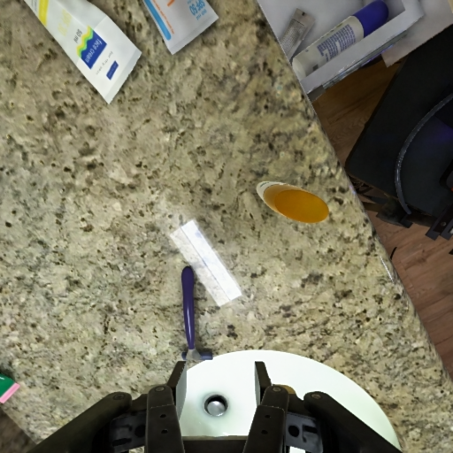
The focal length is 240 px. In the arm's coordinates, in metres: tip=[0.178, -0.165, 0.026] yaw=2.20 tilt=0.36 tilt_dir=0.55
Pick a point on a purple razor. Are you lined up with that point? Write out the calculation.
Purple razor: pixel (188, 307)
Spot straight below the gripper: (226, 289)
Gap right in the image ≈ -0.043 m
Gap up in the image ≈ -0.012 m
Image right, in the arm's axes = (cos(yaw), sin(yaw)) = (cos(2.20), sin(2.20)) = (-0.589, 0.808)
Image up, in the arm's axes = (-sin(yaw), cos(yaw)) = (-0.808, -0.589)
Move = gap right · image right + gap up · image up = -0.043 · (-0.589, 0.808) + (-0.012) · (-0.808, -0.589) = (0.035, -0.028) m
Goal = tip + move = (0.178, -0.165) + (0.035, -0.028) = (0.213, -0.193) m
Distance to move = √(0.035² + (-0.028)²) = 0.045 m
Lined up (within 0.02 m)? 0.045 ≥ 0.02, so no
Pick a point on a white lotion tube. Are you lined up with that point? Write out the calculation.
White lotion tube: pixel (104, 51)
Spot straight below the gripper: (226, 289)
Gap right in the image ≈ -0.111 m
Gap up in the image ≈ 0.248 m
Image right, in the arm's axes = (cos(yaw), sin(yaw)) = (cos(2.20), sin(2.20)) = (-0.589, 0.808)
Image up, in the arm's axes = (-sin(yaw), cos(yaw)) = (-0.808, -0.589)
Move = gap right · image right + gap up · image up = -0.111 · (-0.589, 0.808) + 0.248 · (-0.808, -0.589) = (-0.135, -0.236) m
Goal = tip + move = (0.178, -0.165) + (-0.135, -0.236) = (0.043, -0.401) m
Distance to move = √((-0.135)² + (-0.236)²) = 0.272 m
Lined up (within 0.02 m)? 0.272 ≥ 0.02, so no
